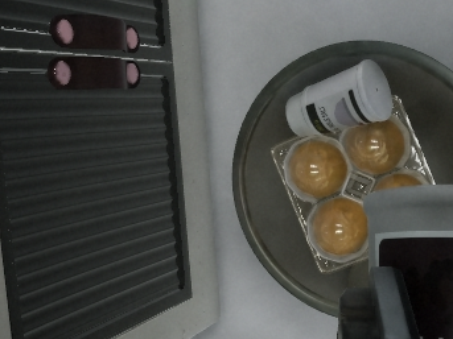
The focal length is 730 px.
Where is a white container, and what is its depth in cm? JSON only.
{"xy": [342, 111], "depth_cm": 50.3}
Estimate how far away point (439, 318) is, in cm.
15.3
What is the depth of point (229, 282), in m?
0.657
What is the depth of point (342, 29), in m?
0.584
